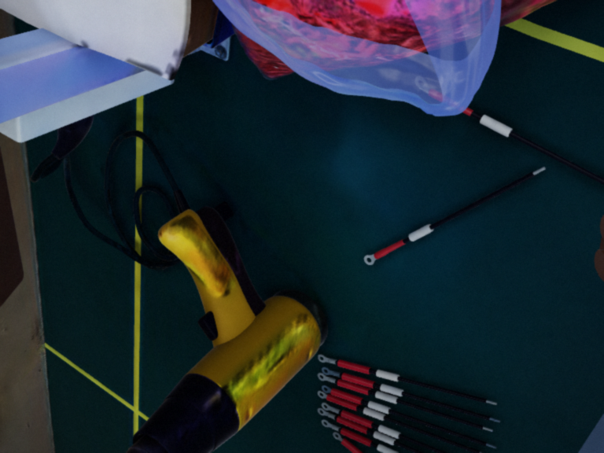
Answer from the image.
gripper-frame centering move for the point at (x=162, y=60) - 10.0 centimeters to the left, 4.7 centimeters down
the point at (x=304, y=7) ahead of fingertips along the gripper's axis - 37.3 centimeters
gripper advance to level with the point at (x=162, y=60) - 40.7 centimeters
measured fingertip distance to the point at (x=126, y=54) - 44.9 centimeters
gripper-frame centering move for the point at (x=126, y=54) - 13.0 centimeters to the left, 4.6 centimeters down
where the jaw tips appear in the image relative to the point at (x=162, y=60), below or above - below
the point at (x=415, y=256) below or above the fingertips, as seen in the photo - below
